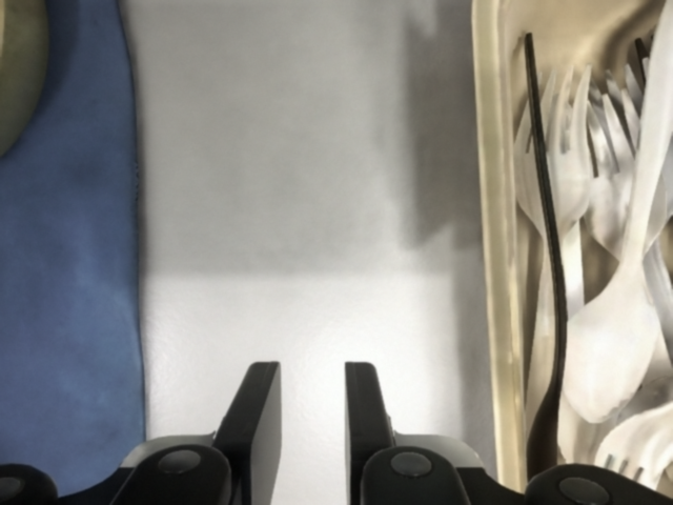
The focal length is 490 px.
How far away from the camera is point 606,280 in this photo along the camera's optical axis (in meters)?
0.182

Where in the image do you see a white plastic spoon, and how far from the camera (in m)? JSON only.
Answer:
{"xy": [605, 371], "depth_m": 0.167}

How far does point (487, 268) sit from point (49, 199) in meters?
0.150

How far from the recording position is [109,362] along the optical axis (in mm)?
184

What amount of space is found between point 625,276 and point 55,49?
206 millimetres

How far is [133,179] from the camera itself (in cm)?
17.3

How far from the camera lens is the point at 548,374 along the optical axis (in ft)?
0.565

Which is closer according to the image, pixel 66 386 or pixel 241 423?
pixel 241 423

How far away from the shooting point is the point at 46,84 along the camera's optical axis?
169 mm

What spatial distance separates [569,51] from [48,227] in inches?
7.63

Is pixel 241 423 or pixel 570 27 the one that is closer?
pixel 241 423

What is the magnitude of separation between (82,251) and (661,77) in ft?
0.647

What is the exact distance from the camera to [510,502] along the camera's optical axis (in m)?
0.060

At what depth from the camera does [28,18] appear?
155 mm

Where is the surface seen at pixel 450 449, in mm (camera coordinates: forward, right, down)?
(73, 17, 29)

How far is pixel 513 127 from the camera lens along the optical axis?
0.172 meters

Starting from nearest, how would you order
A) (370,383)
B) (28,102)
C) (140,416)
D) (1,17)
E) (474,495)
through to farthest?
1. (474,495)
2. (370,383)
3. (1,17)
4. (28,102)
5. (140,416)

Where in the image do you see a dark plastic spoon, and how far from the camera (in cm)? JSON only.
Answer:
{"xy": [535, 460], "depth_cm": 15.4}

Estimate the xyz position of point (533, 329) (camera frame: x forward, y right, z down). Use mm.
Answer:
(185, 74, 29)
